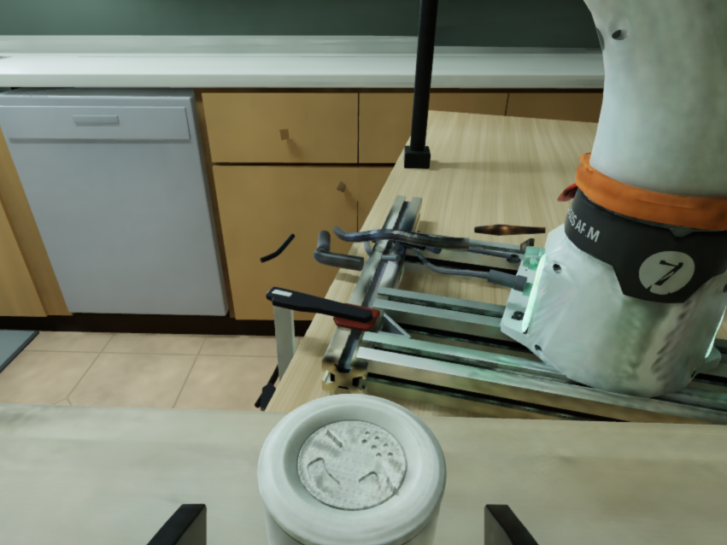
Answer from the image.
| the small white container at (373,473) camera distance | 12.4 cm. |
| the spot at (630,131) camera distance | 32.9 cm. |
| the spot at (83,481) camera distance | 24.0 cm. |
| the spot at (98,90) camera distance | 148.8 cm. |
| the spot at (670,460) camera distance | 26.4 cm. |
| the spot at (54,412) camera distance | 28.1 cm. |
